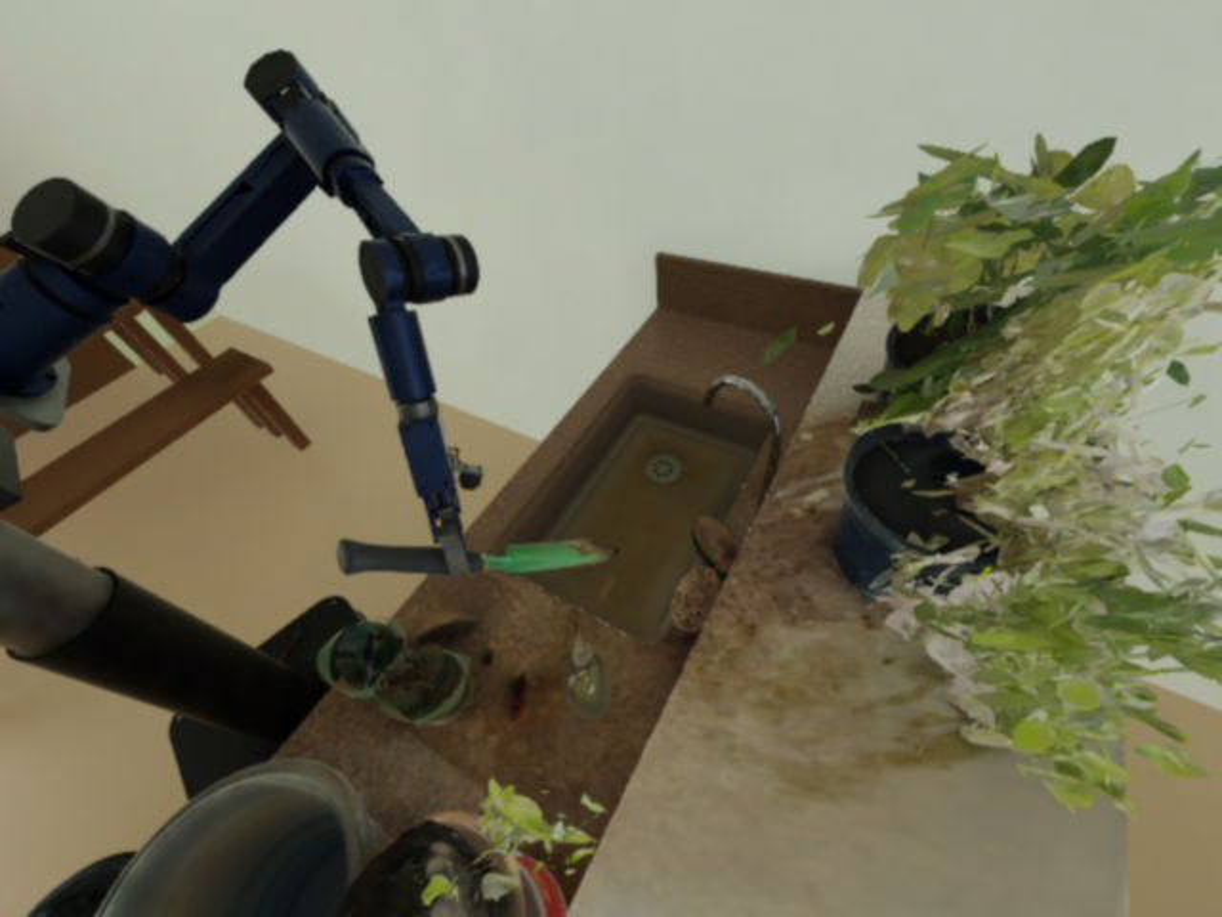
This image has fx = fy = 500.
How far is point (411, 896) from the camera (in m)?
0.363
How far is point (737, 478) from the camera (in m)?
1.098
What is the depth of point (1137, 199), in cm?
42.6
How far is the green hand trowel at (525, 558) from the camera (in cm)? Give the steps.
Physical size ≈ 20.2 cm
Edge pixels: (467, 563), (621, 550)
Apparent size = √((621 - 467)² + (563 - 550)²) = 155 px
Distance from the camera = focal length · physical size / apparent size = 500 · 20.2 / 155 = 65.2 cm
